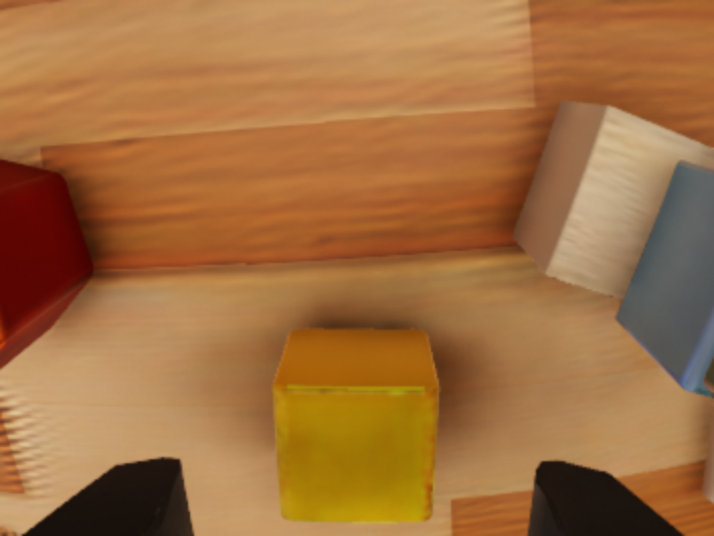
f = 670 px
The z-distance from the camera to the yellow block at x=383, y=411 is 11.4 cm.
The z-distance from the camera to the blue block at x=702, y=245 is 8.6 cm.
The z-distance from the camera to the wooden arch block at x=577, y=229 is 10.5 cm.
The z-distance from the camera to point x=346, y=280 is 13.9 cm.
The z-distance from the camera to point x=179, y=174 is 13.4 cm.
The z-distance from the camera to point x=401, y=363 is 12.3 cm.
